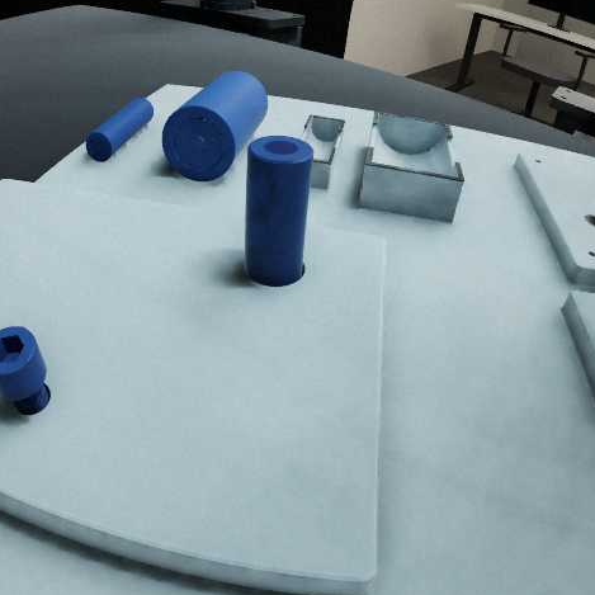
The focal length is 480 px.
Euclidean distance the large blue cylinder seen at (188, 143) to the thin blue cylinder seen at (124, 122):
5.0 centimetres
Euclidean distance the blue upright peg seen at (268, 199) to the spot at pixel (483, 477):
8.2 centimetres
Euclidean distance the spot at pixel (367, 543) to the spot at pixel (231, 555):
2.3 centimetres
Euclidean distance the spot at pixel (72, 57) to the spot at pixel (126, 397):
39.6 centimetres
